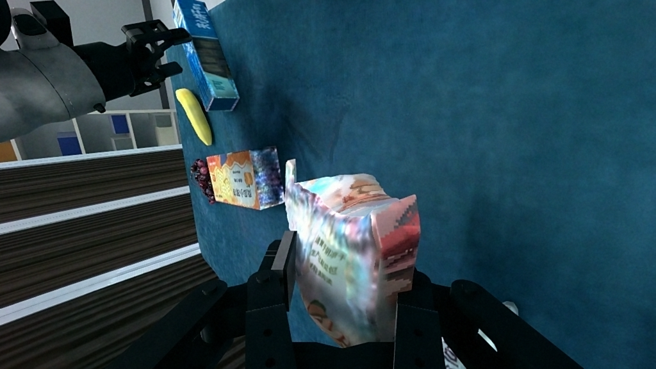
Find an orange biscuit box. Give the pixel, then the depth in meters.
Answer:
[236, 175], 0.455 meters

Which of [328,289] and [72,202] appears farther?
[72,202]

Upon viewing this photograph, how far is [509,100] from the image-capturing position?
19.3 cm

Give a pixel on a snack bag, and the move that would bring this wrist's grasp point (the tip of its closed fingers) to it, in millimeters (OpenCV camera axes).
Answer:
(353, 211), offset (6, -25, -33)

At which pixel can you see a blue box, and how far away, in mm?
(223, 92), 464 mm

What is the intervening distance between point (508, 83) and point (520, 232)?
11.5 cm

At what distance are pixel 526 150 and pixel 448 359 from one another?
18.6 cm

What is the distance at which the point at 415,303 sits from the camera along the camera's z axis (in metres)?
0.089

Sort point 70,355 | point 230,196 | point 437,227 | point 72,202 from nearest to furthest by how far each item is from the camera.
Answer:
point 437,227, point 230,196, point 70,355, point 72,202

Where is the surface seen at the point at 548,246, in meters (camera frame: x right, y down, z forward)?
(0.165, 0.046, 0.194)

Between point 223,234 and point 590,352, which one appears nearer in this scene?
point 590,352

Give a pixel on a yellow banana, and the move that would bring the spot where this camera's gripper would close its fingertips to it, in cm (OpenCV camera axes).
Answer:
[200,122], offset (-30.0, -18.0, 45.9)

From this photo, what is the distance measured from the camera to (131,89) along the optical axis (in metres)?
0.396

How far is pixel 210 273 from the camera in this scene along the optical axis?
2.977 ft

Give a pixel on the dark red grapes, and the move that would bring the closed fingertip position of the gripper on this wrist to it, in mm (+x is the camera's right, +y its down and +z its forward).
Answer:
(204, 172), offset (-315, -68, 511)

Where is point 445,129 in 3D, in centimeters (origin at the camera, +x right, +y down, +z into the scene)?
(10.4, -4.9, 23.0)

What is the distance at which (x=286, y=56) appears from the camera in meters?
0.363

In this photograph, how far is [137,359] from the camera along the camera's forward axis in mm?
70

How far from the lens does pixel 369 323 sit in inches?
3.82

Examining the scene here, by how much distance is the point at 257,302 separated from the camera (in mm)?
89

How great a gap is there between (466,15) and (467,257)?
20.3 cm

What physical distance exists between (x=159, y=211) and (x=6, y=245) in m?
0.461
